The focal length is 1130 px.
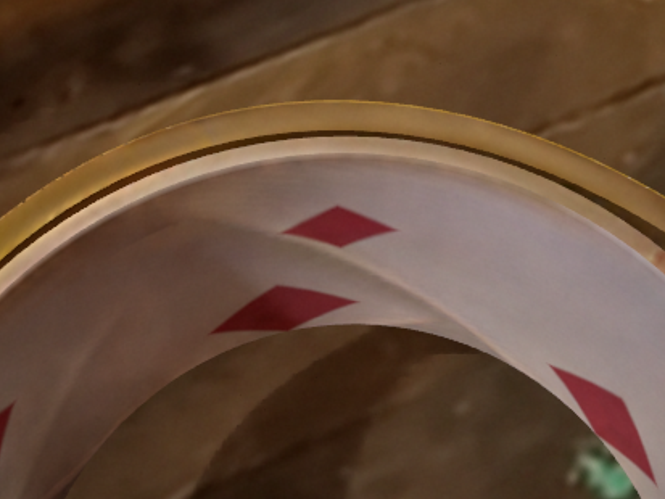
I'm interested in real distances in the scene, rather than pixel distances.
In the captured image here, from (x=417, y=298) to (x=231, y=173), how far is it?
4.0cm

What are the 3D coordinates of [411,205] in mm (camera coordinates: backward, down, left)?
(-114, -4, -8)

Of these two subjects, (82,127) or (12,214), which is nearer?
(12,214)

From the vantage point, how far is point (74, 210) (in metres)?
0.105

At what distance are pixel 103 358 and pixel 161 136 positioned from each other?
3.1cm

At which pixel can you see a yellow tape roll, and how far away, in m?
(527, 272), 0.118 m

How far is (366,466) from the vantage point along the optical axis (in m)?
0.180

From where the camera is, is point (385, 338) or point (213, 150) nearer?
point (213, 150)

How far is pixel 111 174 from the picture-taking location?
0.347 feet

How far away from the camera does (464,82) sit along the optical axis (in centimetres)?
20.9

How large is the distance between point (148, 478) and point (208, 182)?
3.43 inches

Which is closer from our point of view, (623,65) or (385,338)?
(385,338)

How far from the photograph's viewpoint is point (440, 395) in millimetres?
184

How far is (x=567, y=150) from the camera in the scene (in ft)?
0.345

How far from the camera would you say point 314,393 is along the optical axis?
18.5 cm

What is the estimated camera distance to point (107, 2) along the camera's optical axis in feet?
0.717

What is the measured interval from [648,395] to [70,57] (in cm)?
13.5

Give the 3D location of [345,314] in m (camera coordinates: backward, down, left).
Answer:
(-0.145, 0.008, -0.002)
